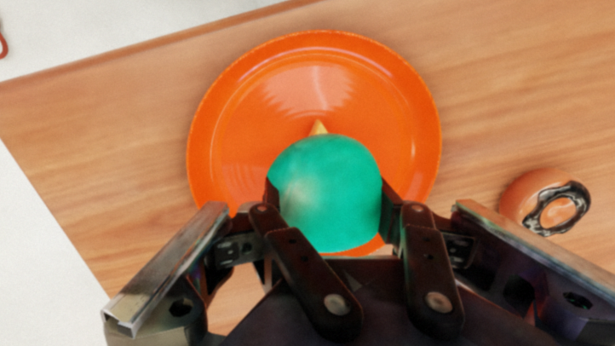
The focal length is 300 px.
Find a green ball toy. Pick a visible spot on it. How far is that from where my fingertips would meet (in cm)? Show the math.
Where the fingertips would meet: at (322, 188), depth: about 17.1 cm
Green ball toy: at (326, 207), depth: about 13.2 cm
Ahead = object depth - fingertip depth = 13.2 - 17.1 = -3.9 cm
Right of the fingertips: about -0.2 cm
Down from the fingertips: about 0.7 cm
Straight-line distance = sqrt(ahead^2 + right^2 + down^2) = sqrt((-3.9)^2 + (-0.2)^2 + 0.7^2) = 4.0 cm
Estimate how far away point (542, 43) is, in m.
0.207
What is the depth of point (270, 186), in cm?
14.8
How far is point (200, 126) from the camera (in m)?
0.205
